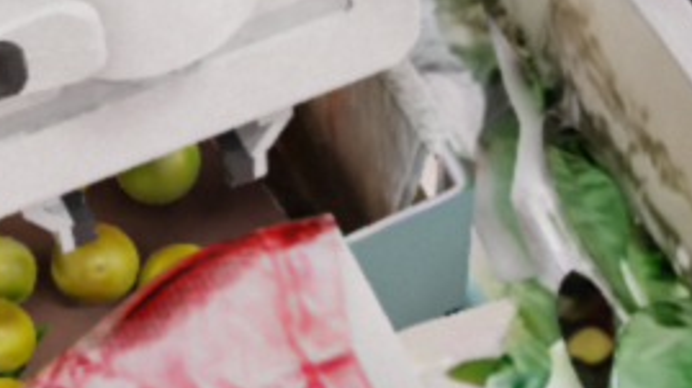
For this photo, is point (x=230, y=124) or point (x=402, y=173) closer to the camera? Point (x=230, y=124).
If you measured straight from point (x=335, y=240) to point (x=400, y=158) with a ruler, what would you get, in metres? 0.082 m.
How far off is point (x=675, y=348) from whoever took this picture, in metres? 0.752 m.
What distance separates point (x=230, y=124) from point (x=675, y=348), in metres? 0.275 m.
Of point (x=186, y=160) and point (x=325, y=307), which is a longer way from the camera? Point (x=186, y=160).
